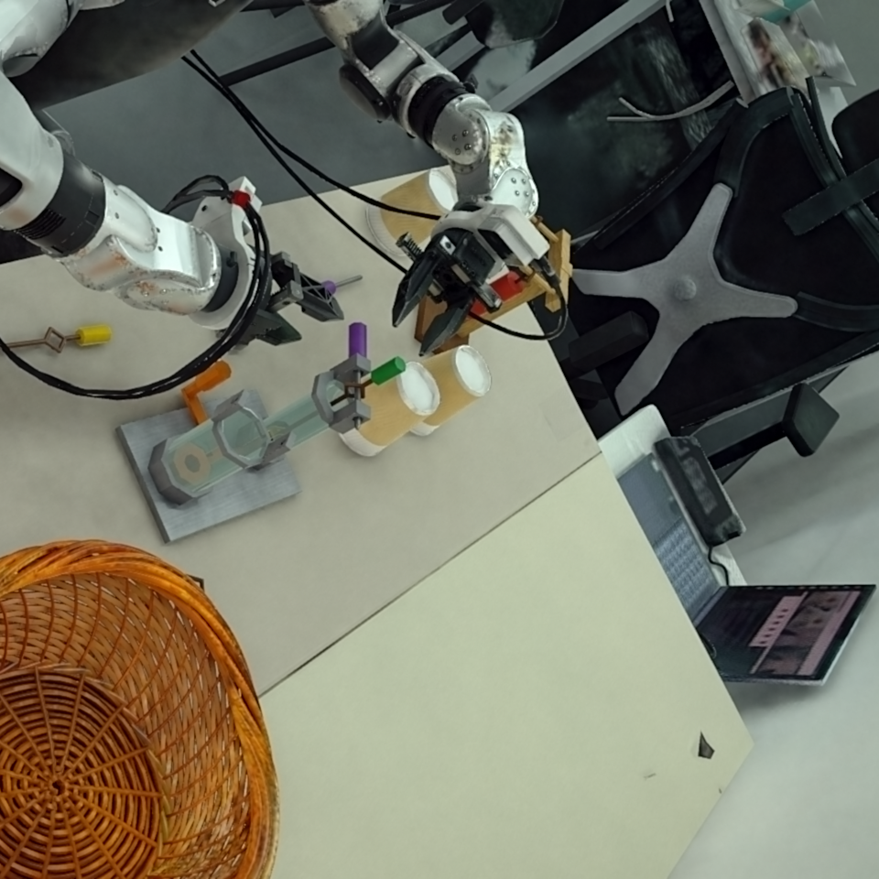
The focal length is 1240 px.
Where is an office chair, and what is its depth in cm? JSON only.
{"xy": [749, 259], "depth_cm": 219.6}
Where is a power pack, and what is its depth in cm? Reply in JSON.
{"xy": [684, 457], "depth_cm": 199.3}
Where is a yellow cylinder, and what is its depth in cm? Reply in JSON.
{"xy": [91, 334], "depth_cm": 98.5}
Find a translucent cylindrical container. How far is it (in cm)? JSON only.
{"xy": [210, 471], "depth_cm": 95.1}
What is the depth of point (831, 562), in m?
2.08
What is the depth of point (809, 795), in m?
1.29
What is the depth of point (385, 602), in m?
1.13
